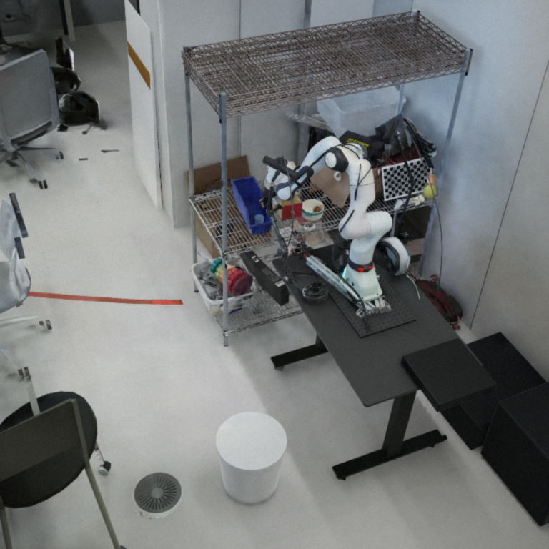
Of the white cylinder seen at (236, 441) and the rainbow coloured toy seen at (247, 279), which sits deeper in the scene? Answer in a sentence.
The farther one is the rainbow coloured toy.

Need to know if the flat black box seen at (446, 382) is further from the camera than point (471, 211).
No

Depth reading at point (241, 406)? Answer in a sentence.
Point (241, 406) sits about 4.14 meters away.

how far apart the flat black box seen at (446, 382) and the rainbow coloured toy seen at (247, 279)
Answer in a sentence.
That's roughly 1.48 meters.

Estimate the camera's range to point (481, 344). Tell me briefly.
4.27 meters, roughly.

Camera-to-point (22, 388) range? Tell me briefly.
4.18 meters from the camera.

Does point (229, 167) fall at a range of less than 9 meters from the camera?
Yes

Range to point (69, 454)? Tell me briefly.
3.13 meters.

